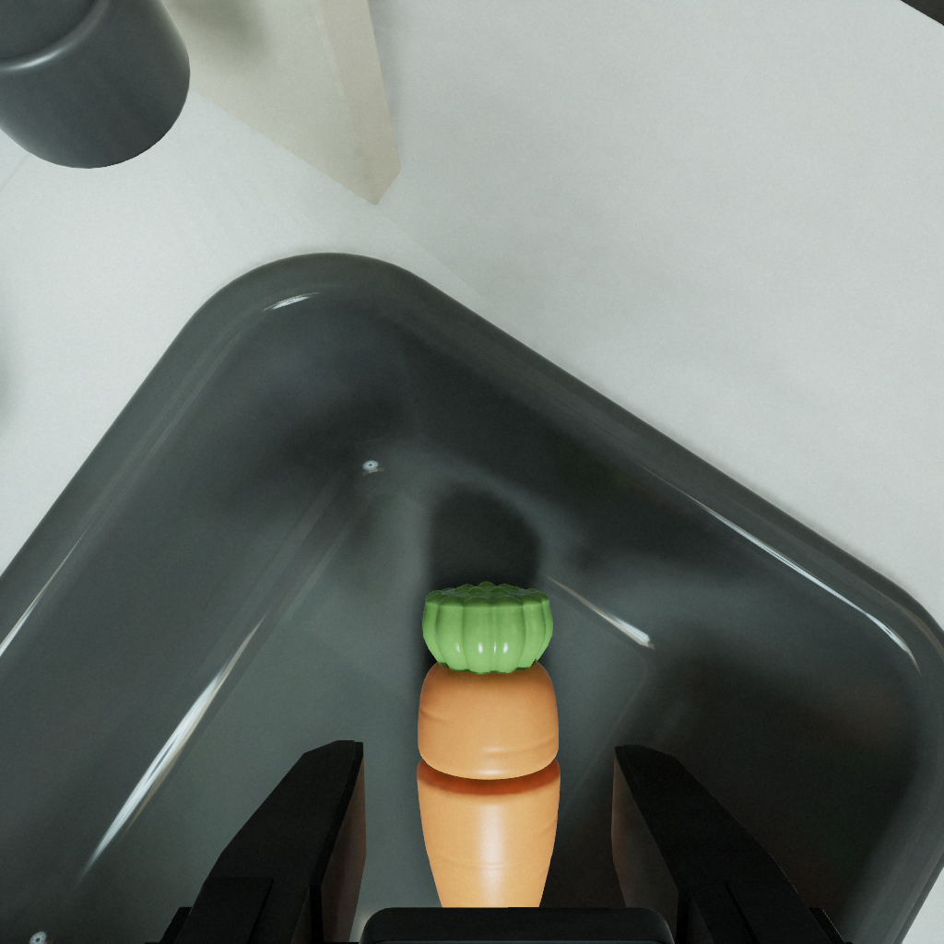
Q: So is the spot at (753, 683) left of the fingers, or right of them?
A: right
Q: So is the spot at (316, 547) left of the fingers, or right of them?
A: left
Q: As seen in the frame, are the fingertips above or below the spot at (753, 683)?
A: Below
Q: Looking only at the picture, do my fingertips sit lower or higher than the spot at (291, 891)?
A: Higher
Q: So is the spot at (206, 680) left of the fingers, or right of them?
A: left
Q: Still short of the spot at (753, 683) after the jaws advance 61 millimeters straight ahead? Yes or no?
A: No
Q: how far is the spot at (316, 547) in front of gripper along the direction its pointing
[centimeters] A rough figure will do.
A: 6
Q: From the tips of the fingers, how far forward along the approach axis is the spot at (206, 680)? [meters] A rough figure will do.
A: 0.05
